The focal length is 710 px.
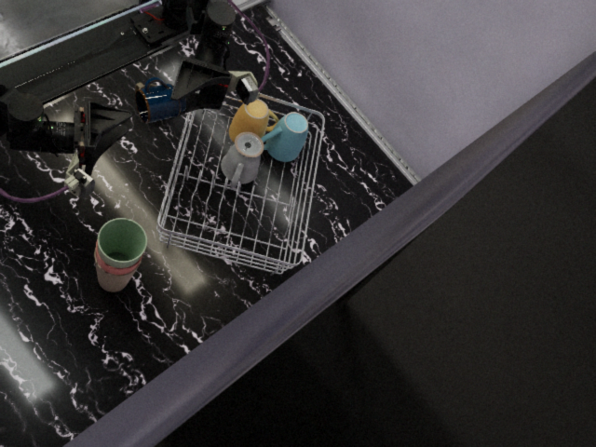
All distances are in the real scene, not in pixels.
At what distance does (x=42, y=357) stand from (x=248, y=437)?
3.158 feet

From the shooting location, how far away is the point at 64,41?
1645mm

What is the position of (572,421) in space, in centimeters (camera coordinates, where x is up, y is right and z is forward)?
(-70.5, 97.8, 252.5)

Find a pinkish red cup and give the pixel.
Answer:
[117, 270]

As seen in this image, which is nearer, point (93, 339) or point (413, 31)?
point (93, 339)

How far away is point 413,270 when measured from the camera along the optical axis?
2.59m

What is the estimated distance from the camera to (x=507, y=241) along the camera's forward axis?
2784mm

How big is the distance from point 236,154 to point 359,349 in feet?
3.53

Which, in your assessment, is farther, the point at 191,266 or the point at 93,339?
the point at 191,266

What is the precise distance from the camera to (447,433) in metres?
2.36

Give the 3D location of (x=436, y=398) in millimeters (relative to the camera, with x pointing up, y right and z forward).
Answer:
(-592, 469, 2401)

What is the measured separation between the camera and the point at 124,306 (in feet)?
4.69

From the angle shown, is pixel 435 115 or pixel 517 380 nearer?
pixel 435 115

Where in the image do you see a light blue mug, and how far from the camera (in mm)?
(291,128), 1589 mm

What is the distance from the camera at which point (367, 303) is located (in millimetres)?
2476

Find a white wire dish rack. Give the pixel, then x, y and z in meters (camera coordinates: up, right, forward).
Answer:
[288,264], at (-0.083, -0.020, 1.453)

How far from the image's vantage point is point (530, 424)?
2.47m

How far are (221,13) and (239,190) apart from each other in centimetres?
40.3

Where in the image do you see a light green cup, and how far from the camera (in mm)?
(122, 234), 1340 mm

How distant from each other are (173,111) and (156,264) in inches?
13.45

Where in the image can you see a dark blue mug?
(158, 97)

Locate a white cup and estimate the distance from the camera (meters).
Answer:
[243,155], 1.526 meters

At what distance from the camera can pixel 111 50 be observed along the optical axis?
1.68 metres
